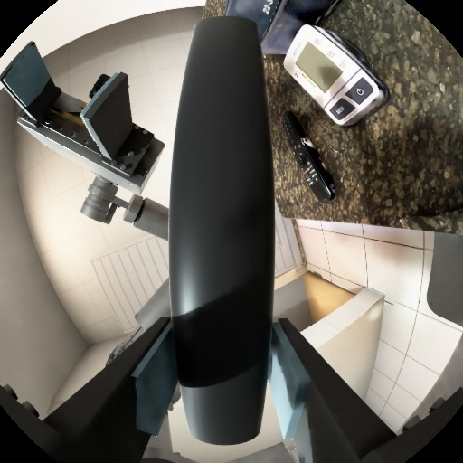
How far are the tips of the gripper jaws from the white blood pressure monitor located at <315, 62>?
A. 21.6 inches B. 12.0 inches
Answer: B. 12.0 inches
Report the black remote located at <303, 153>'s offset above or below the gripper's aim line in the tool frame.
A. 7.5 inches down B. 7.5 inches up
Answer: B. 7.5 inches up
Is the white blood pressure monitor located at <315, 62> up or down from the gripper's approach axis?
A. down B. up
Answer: B. up
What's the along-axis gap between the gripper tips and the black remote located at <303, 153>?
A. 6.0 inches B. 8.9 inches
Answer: B. 8.9 inches
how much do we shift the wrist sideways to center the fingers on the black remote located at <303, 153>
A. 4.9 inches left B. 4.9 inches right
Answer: B. 4.9 inches right
